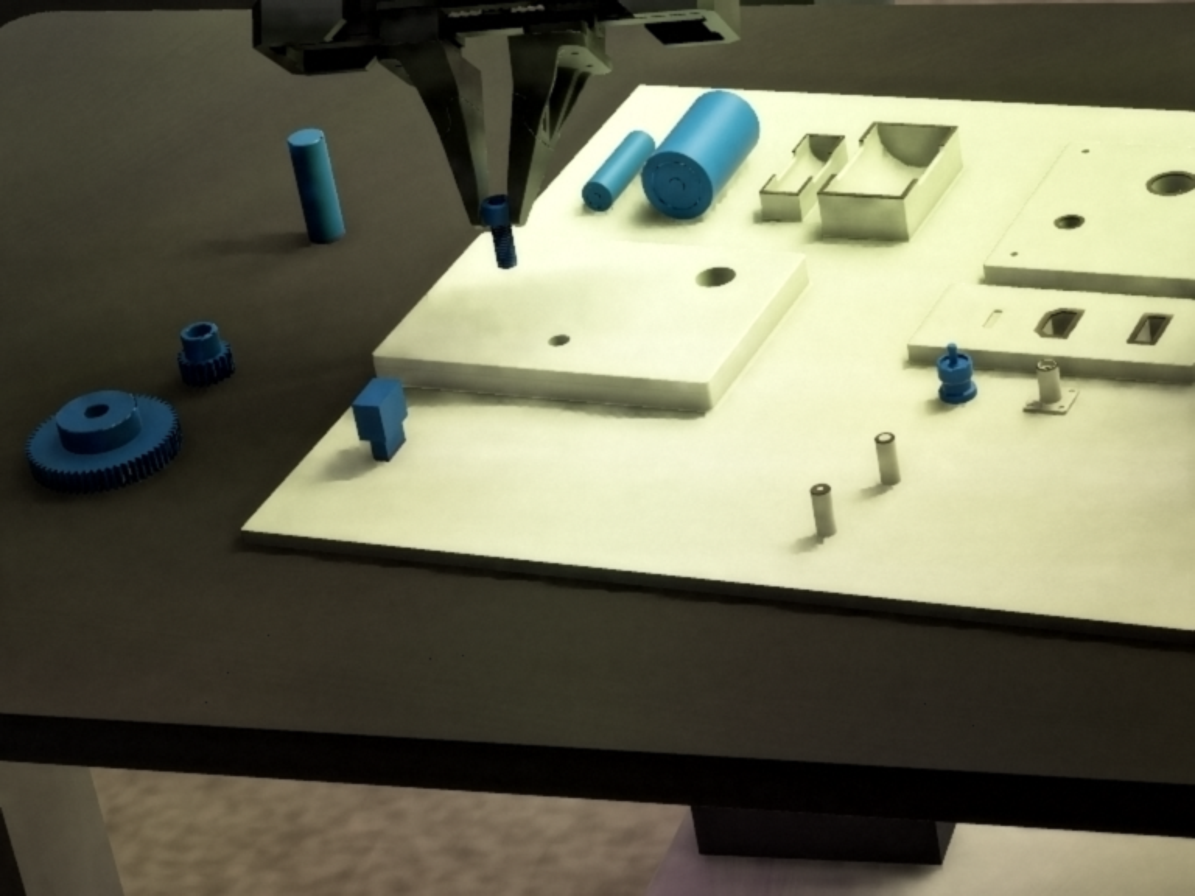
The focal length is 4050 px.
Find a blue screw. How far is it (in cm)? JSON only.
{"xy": [497, 217], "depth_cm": 159.1}
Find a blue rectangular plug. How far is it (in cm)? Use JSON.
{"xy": [380, 425], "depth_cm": 157.5}
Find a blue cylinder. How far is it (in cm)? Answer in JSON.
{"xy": [307, 164], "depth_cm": 175.4}
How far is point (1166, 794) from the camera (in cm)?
133.9
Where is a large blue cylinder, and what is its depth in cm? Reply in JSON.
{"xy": [690, 168], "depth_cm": 170.9}
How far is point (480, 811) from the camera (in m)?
2.877
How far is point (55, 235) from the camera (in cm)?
182.6
